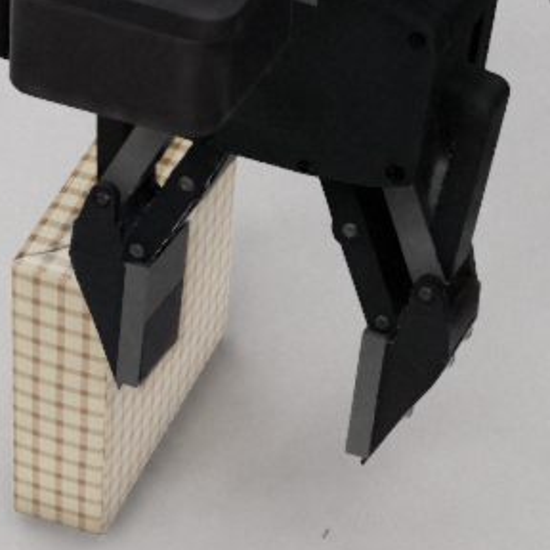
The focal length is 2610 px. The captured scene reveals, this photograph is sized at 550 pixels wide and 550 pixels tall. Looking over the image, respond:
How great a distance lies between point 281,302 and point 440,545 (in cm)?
11.6

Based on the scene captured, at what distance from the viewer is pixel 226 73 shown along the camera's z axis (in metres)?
0.491

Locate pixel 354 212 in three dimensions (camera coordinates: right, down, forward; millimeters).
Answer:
(19, -15, 620)

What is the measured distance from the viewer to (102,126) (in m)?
0.639

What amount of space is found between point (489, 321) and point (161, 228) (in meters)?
0.249

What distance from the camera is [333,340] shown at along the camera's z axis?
0.859 meters

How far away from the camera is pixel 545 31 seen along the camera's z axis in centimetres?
98.8

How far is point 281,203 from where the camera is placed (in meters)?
0.908

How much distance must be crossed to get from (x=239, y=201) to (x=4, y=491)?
0.512 feet

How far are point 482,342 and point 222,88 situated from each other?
0.383 metres

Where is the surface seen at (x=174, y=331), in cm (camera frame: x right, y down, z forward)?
(-2.6, 1.5, 68.2)

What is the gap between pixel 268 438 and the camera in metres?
0.826

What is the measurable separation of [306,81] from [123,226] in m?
0.078

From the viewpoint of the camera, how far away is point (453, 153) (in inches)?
23.90

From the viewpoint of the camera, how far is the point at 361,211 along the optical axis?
619mm

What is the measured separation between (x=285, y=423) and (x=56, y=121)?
0.167 meters

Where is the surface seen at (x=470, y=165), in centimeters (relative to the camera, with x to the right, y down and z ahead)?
(4.6, -2.6, 60.7)

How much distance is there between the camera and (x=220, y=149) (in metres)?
0.608
